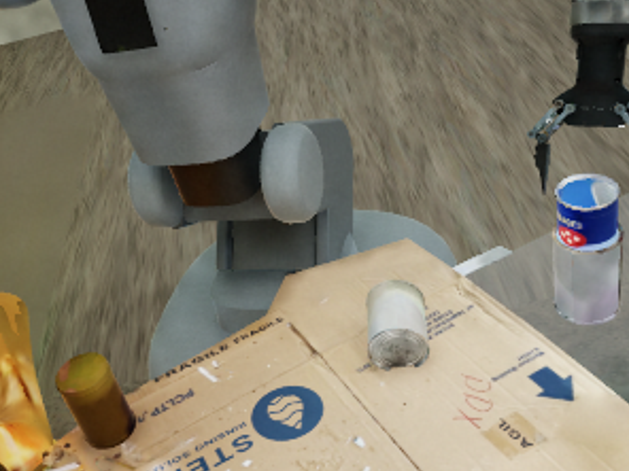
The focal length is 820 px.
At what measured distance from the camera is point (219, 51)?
1.003 metres

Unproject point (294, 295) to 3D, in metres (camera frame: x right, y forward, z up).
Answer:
(-0.030, 1.194, -0.088)

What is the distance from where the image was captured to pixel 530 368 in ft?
3.247

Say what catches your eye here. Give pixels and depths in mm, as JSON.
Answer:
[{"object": "brown can", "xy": [86, 374], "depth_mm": 989}, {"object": "bare grey can", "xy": [398, 312], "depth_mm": 1020}]

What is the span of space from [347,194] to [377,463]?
2.083 ft

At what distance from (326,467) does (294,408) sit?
0.343ft

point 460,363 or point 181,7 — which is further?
point 460,363

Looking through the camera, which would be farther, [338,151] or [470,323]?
[338,151]

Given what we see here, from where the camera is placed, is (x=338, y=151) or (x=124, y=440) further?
(x=338, y=151)

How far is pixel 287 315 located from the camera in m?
1.163

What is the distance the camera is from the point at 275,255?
1.395 m

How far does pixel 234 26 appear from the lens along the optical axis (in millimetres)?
1004

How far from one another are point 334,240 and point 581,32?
0.572 m

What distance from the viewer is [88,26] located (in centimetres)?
98.4

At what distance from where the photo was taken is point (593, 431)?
2.958 ft

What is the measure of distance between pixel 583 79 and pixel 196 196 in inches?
21.06

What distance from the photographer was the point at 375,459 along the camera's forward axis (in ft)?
3.056

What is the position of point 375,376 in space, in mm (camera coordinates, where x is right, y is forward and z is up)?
(75, 1035, -177)
